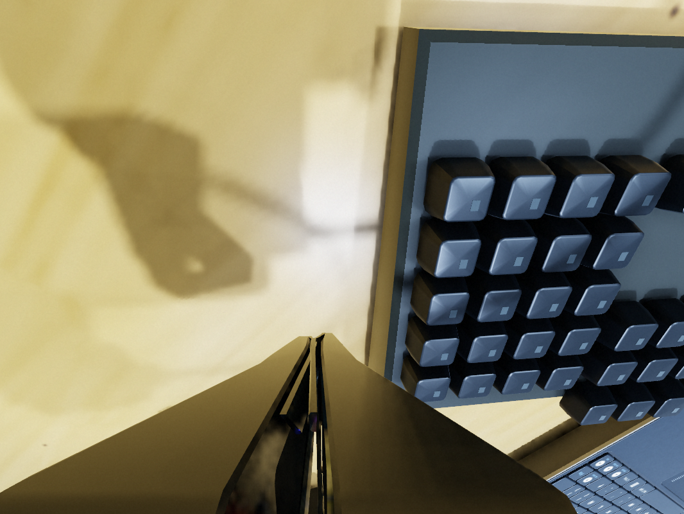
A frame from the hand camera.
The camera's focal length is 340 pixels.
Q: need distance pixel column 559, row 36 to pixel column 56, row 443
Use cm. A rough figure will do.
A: 29 cm
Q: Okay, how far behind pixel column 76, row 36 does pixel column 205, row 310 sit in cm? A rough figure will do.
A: 6 cm
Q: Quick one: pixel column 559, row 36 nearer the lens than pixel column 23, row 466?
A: Yes
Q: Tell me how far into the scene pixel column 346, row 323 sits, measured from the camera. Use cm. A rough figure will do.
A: 17 cm
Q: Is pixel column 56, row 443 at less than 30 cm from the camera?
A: Yes
